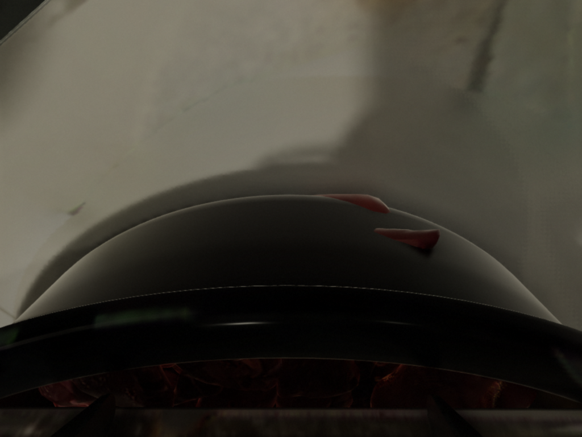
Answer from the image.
Prompt: Find the distance between the spot at pixel (234, 383) and the camera.
1: 17 in
2: 67 in
3: 9 in
4: 34 in
Response: 3

Prompt: What is the true 3D distance from the spot at pixel (180, 394) to the round black container located at (221, 275)?
1: 9 in
2: 35 in
3: 5 in
4: 18 in
Response: 3

Prompt: Based on this photo, what's the distance between the spot at pixel (542, 377) and the spot at pixel (234, 383)?
1: 6 in
2: 3 in
3: 2 in
4: 4 in
Response: 1

Prompt: How far back from the lens is the round black container located at (221, 275)?
1: 10 in
2: 6 in
Response: 2

Prompt: The spot at pixel (185, 252) and the spot at pixel (180, 394): which of them is farther from the lens?
1: the spot at pixel (185, 252)
2: the spot at pixel (180, 394)
Response: 2

Prompt: The spot at pixel (542, 377) and the spot at pixel (388, 368): which is further from the camera?
1: the spot at pixel (388, 368)
2: the spot at pixel (542, 377)
Response: 1

Prompt: Camera-wise, the spot at pixel (491, 433) or the spot at pixel (353, 214), which is closer?
1: the spot at pixel (491, 433)
2: the spot at pixel (353, 214)
Response: 1

Prompt: What's the 3D distance the spot at pixel (388, 368) to the spot at pixel (491, 433)?
1: 9 in
2: 5 in
Response: 2

